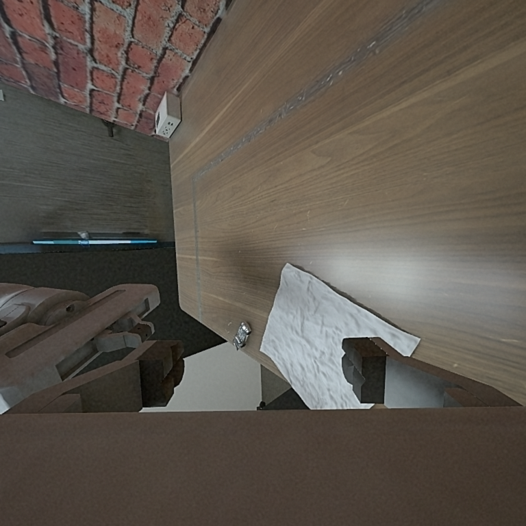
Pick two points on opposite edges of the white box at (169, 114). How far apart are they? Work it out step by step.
Physical span ~ 15.2 cm
Edge pixels: (160, 135), (178, 96)
Span in pixels = sqrt((178 - 160)**2 + (135 - 96)**2) = 43 px
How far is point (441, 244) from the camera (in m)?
0.189
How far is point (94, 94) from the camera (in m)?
0.645
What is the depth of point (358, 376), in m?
0.074
